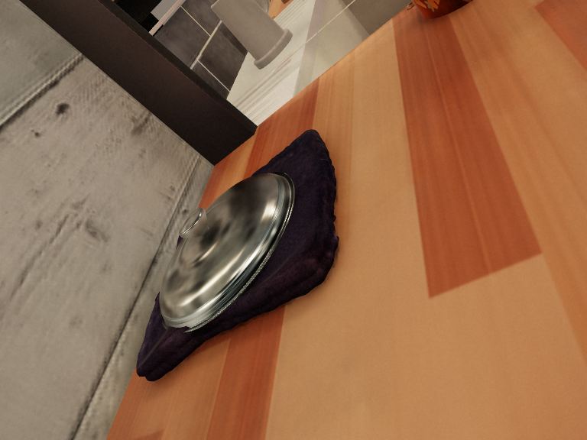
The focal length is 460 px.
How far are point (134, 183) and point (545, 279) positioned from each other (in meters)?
0.248

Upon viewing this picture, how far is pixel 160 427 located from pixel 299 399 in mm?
76

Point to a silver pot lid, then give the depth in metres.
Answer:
(225, 250), 0.189 metres

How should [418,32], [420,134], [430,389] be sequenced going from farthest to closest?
[418,32] → [420,134] → [430,389]

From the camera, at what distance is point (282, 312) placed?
170mm

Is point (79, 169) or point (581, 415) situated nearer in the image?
point (581, 415)

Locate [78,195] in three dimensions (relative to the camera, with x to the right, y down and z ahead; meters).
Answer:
(-0.120, -0.014, 0.255)

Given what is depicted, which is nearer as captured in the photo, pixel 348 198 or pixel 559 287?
pixel 559 287

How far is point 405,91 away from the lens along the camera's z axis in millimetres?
209

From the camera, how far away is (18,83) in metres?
0.260

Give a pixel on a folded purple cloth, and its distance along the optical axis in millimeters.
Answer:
[316, 196], 186 millimeters

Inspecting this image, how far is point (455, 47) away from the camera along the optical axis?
201 millimetres

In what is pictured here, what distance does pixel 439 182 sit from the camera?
5.97 inches

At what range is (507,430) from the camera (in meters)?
0.090

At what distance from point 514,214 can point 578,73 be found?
0.052 metres

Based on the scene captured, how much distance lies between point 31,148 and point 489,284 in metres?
0.238

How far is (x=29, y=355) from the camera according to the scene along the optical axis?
0.198 metres

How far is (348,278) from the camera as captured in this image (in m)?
0.155

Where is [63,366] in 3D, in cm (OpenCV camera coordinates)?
(-10.4, 6.6, 20.7)
